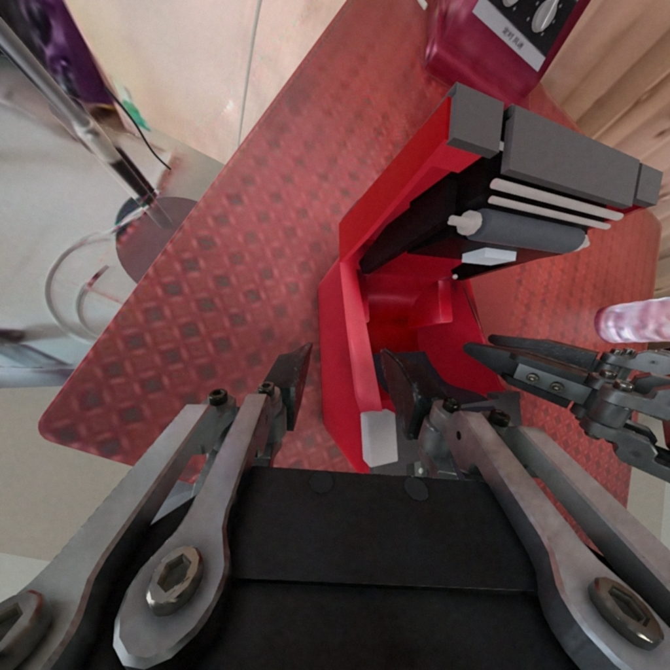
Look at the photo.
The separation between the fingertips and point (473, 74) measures 41.8 cm.
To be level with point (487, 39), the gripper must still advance 25.0 cm.
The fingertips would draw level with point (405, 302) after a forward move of 7.9 cm.
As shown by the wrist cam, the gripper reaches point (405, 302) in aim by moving up.
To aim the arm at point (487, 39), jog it 17.8 cm right and 30.9 cm up.
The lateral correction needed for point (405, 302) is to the right.
